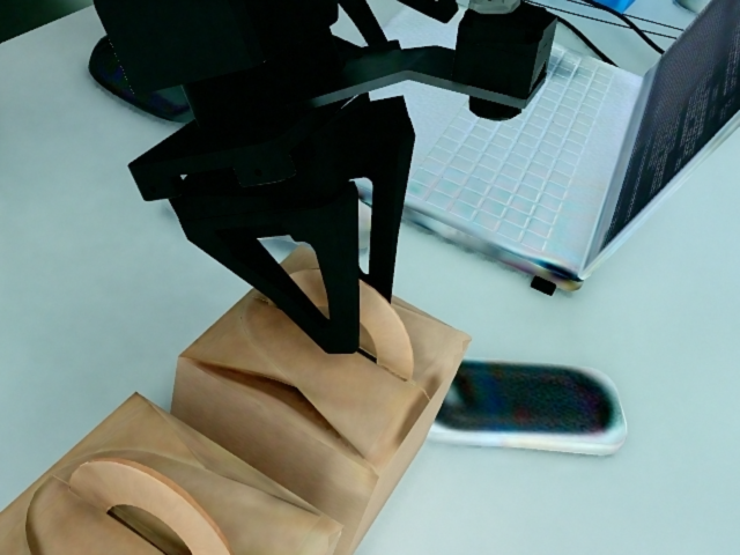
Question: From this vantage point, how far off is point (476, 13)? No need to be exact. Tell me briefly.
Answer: Close to 26 cm.

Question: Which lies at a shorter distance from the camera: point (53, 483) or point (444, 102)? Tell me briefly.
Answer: point (53, 483)

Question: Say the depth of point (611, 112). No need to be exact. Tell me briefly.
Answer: Close to 77 cm.

